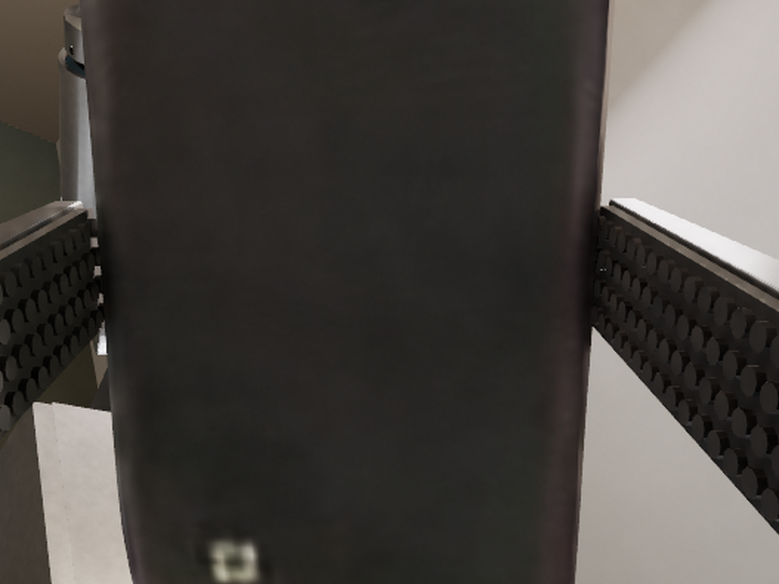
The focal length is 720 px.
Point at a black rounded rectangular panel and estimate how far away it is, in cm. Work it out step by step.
Pixel: (294, 257)
Edge pixels: (88, 119), (607, 119)
Apparent size = 607 - 88 = 519 px
Actual size ≈ 8.1 cm
Depth = focal length · actual size / apparent size = 720 · 8.1 / 519 = 11.2 cm
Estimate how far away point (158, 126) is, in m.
0.113
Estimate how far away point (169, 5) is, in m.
0.109
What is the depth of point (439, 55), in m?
0.111
